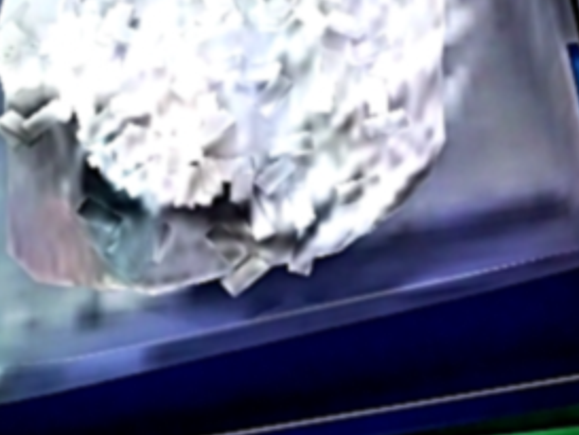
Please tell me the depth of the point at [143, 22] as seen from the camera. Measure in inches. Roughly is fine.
23 inches
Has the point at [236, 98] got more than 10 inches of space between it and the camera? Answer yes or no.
yes
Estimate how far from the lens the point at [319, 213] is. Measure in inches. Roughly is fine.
21 inches
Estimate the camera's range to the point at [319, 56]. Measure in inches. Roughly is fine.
22 inches
